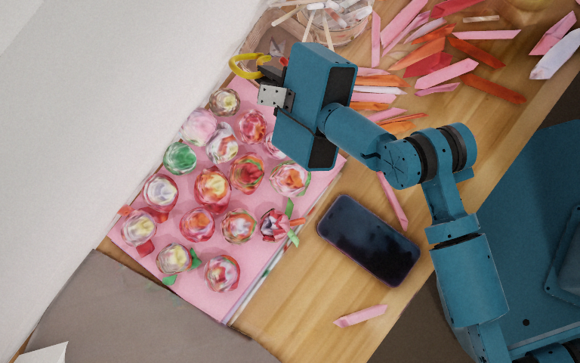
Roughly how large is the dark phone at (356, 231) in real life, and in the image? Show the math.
Real span ≈ 15.1 cm
Opposite edges: (327, 210), (410, 271)
Span in pixels = sqrt((410 - 327)^2 + (271 - 210)^2) = 103 px
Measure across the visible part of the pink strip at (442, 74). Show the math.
Real span ≈ 10.0 cm
Opposite edges: (414, 86), (476, 61)
Span in pixels = sqrt((476 - 414)^2 + (86 - 61)^2) = 67 px
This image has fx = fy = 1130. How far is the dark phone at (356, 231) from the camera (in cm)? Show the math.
Depth = focal length * real span / span in pixels = 1130 * 15.1 / 103 = 165.7 cm
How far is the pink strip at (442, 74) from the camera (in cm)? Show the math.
Depth = focal length * real span / span in pixels = 1130 * 10.0 / 67 = 168.7 cm
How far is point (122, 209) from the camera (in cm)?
162.3
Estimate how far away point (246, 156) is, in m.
1.63
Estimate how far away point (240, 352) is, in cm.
163.1
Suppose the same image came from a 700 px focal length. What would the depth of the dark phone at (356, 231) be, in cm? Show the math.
Depth = focal length * real span / span in pixels = 700 * 15.1 / 103 = 102.6 cm
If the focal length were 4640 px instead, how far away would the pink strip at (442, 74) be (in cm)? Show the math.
Depth = focal length * real span / span in pixels = 4640 * 10.0 / 67 = 692.5 cm
